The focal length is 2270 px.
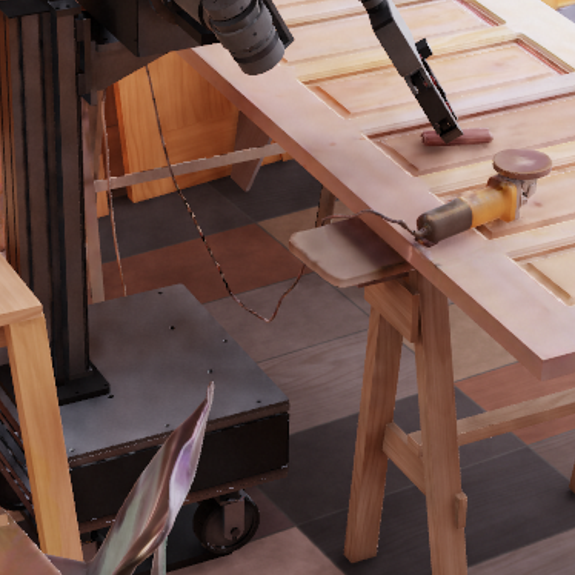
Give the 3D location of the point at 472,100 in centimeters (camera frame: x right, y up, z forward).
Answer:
(36.8, 37.1, 451.5)

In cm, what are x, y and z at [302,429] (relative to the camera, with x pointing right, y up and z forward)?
(3.3, -32.3, 515.7)

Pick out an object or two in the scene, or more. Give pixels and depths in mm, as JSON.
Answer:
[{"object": "yellow disc sander", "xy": [492, 200], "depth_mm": 4038}, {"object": "wooden board", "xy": [340, 246], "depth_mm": 4067}, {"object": "trestle", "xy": [412, 305], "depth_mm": 4103}]

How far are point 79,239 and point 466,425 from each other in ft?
2.744

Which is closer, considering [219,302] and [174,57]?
[219,302]

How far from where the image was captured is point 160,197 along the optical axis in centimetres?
612.8

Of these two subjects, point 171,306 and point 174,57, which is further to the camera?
point 174,57

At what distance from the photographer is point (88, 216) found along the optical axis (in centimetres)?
524.6

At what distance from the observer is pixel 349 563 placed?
15.489 ft

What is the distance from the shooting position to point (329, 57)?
15.481ft

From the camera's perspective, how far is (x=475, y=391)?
5.308 meters

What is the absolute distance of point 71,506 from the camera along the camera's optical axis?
427.1 cm

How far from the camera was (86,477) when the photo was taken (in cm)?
435.6

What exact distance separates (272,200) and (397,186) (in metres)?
1.954

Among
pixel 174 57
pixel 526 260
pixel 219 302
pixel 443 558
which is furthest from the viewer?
pixel 174 57

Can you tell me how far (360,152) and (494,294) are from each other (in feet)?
1.878

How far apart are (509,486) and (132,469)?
976 millimetres

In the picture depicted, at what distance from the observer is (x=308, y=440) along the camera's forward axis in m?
5.119
